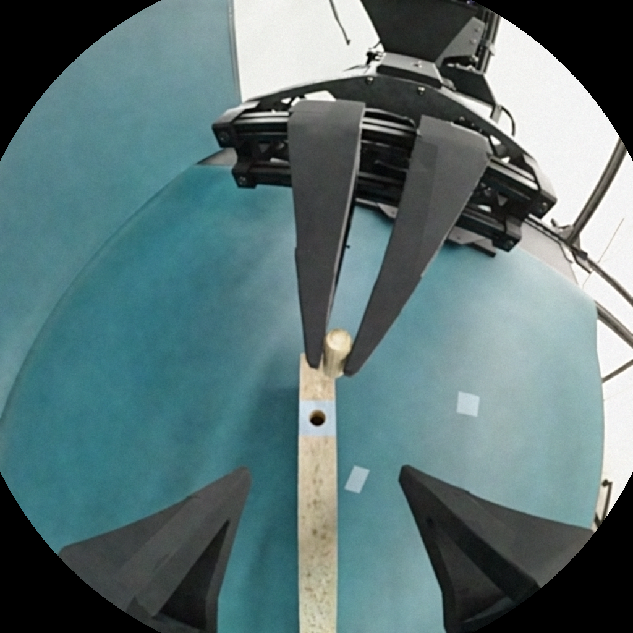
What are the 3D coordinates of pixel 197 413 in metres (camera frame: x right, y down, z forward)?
(-0.086, 0.070, 0.152)

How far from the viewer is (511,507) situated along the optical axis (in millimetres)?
104

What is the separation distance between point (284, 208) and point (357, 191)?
0.194 metres

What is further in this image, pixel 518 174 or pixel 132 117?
pixel 132 117

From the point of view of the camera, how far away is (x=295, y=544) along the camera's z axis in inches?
4.15

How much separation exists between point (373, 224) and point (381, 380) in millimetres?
174

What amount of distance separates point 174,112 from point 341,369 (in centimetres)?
46.8

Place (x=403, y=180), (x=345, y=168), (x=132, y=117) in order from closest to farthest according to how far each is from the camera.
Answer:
(x=345, y=168), (x=403, y=180), (x=132, y=117)

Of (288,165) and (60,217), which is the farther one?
(60,217)

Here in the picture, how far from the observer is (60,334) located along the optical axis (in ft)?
0.591

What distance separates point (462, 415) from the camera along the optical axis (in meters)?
0.151

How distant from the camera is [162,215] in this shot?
0.292 m

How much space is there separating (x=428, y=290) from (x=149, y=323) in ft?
0.877

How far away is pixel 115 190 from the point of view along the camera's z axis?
0.781 feet

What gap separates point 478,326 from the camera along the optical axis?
0.635 ft

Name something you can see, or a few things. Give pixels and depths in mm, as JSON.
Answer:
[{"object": "light wooden rod", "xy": [332, 367], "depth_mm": 74}, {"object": "wooden board", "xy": [318, 556], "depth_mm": 68}]

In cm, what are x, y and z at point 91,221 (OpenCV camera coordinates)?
(-31.9, -13.5, 22.0)

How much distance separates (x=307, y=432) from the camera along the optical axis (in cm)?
10.0
